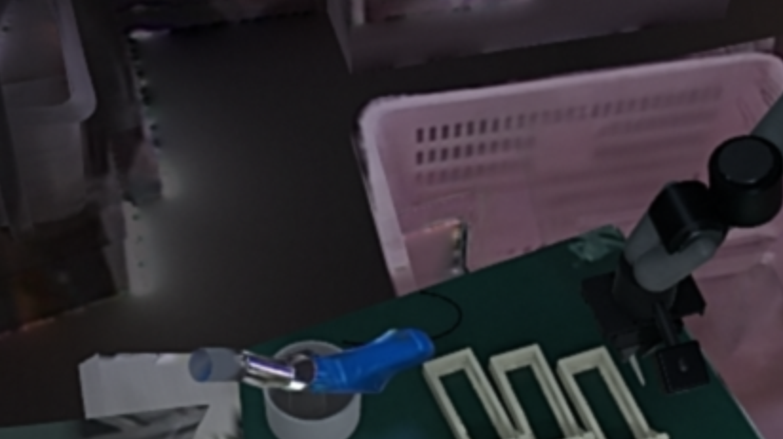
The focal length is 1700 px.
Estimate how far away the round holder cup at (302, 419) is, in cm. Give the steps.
True span: about 8.8 cm
Edges: (268, 417), (356, 423)
Span in pixels = sqrt((356 - 268)^2 + (423 - 417)^2) = 88 px
Depth = focal length * true span / span in pixels = 1700 * 8.8 / 88 = 170.0 cm
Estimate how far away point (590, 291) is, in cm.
158.7
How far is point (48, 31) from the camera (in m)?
2.851
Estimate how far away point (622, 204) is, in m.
2.359
